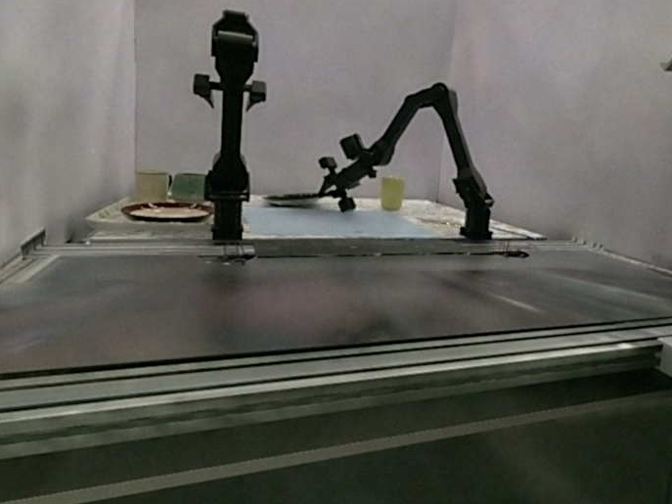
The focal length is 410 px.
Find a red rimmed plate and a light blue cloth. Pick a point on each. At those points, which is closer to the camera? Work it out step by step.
Red rimmed plate: pixel (172, 214), depth ≈ 101.0 cm
Light blue cloth: pixel (367, 220), depth ≈ 118.3 cm
Depths: 101.0 < 118.3
Answer: red rimmed plate
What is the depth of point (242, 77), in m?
0.76
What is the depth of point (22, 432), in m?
0.30
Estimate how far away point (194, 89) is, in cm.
105.6
